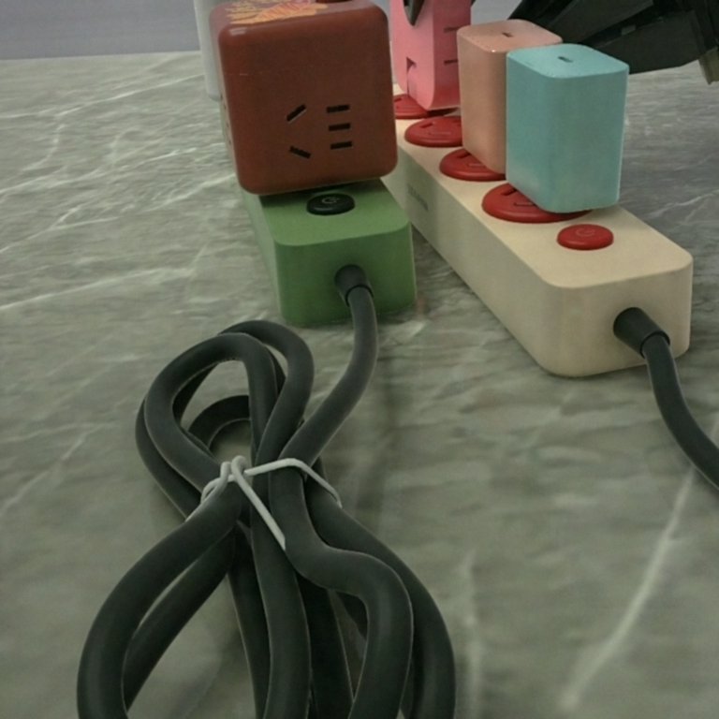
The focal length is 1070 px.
Which is nearer to the camera, would you say: the spot at <177, 575> or the red cube plug at pixel <288, 81>?
A. the red cube plug at pixel <288, 81>
B. the spot at <177, 575>
B
Can you tell me whether the light blue plug at pixel <554, 153> or the spot at <634, 212> is closer to the camera?
A. the spot at <634, 212>
B. the light blue plug at pixel <554, 153>
B
Estimate depth: the spot at <330, 282>.
A. 34.3 cm
B. 13.9 cm
C. 21.8 cm
D. 8.8 cm
A
Compared with the spot at <623, 269>, is the spot at <707, 467> closer to the camera?
A. No
B. Yes
B
How far off is the spot at <679, 351> from whoever took this picture?
A. 19.0 cm
B. 50.8 cm
C. 83.0 cm
D. 31.0 cm
D
How far back from the lens is the spot at <579, 697>?
A. 9.2 cm
B. 20.1 cm
B
